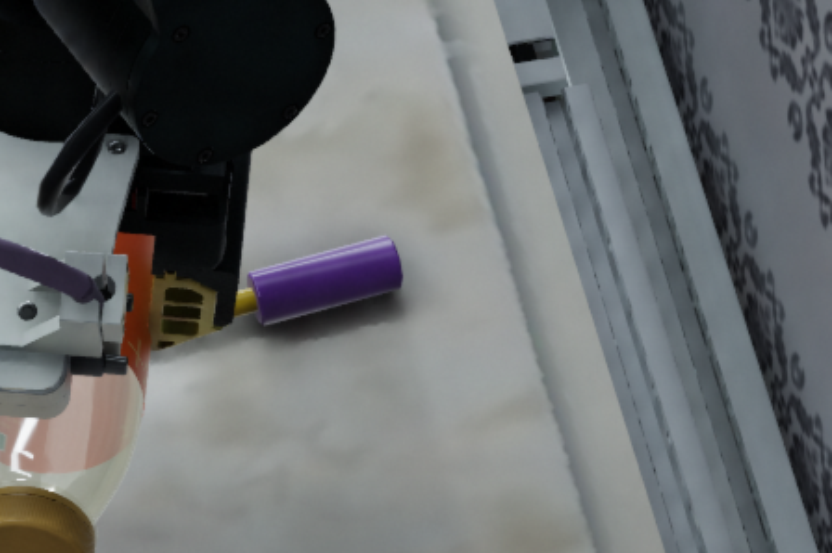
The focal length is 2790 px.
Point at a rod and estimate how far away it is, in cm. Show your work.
Position in the image: (279, 297)
Edges: (308, 256), (323, 309)
Span in the image = sqrt((323 - 308)^2 + (309 - 256)^2) = 55 px
Physical span ≈ 1.9 cm
Depth = focal length * physical span / span in the image = 2790 * 1.9 / 55 = 96.4 cm
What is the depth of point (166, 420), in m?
0.962
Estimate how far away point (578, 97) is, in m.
1.035
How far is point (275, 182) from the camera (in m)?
1.001
